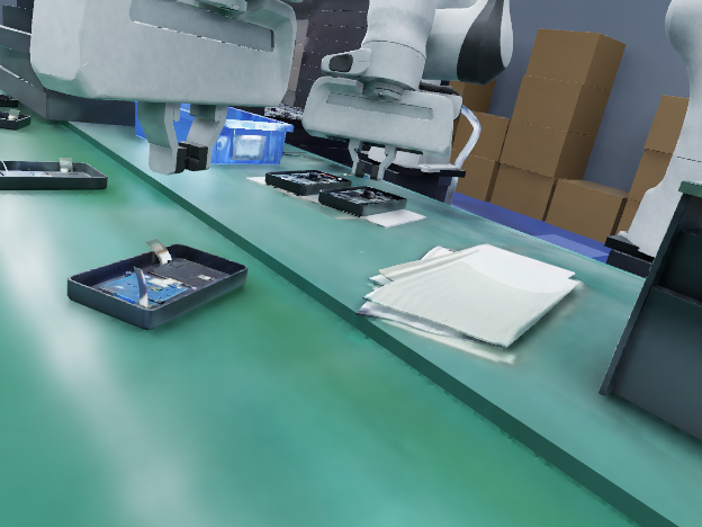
Question: So how far away from us is the pale hose at pixel (469, 116) in this picture? (Unit: cm)
Answer: Roughly 188.4 cm.

Question: Which object has the greater depth, the point at (150, 501) or the point at (443, 73)?
Answer: The point at (443, 73).

Question: The point at (443, 73) to the pale hose at pixel (469, 116), how far? (Unit: cm)
Answer: Roughly 116.8 cm.

